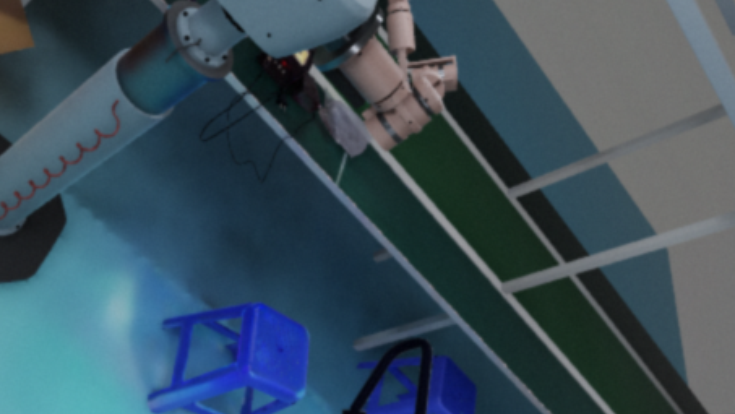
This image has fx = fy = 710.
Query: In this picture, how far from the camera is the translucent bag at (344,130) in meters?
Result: 2.29 m
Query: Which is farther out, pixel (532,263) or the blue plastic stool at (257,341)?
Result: Pixel (532,263)
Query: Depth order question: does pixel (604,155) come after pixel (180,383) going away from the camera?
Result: Yes
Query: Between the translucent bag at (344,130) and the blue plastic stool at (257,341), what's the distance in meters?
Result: 0.72 m
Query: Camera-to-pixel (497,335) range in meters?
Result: 2.73 m
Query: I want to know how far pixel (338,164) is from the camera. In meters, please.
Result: 2.26 m
